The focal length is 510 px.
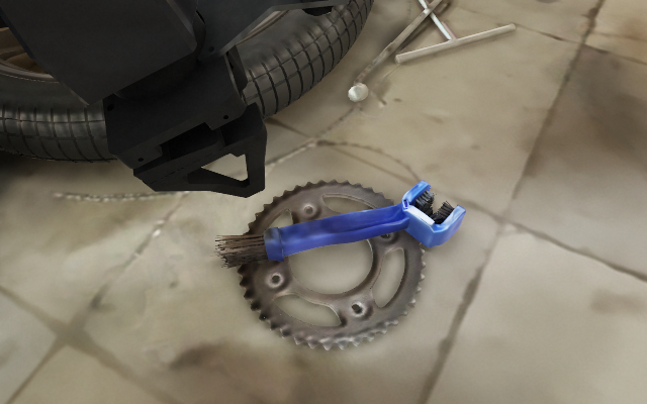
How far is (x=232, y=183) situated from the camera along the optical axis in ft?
0.999

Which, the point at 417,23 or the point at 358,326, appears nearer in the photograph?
the point at 358,326

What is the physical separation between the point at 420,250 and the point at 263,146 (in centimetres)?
24.3

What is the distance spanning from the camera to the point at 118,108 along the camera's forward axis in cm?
24.6

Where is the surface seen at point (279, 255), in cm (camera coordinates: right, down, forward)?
(-3.8, 4.6, 44.7)

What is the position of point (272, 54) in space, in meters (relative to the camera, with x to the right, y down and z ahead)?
(-0.050, -0.146, 0.507)

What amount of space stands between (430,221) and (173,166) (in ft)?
0.845

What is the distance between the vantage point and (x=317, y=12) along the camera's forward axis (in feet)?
0.840

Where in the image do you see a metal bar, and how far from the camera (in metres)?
(354,95), 0.555 metres

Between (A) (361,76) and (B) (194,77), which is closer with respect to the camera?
(B) (194,77)

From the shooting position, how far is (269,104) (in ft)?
1.710

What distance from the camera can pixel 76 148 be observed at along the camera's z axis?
489 millimetres

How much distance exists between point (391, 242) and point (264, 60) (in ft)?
0.710

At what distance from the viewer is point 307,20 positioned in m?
0.530

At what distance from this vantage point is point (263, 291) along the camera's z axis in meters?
0.447

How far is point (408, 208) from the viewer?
454 millimetres

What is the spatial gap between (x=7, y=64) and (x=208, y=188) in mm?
400

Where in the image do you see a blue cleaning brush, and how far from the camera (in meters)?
[334, 229], 0.454 meters

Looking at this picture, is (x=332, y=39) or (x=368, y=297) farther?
(x=332, y=39)
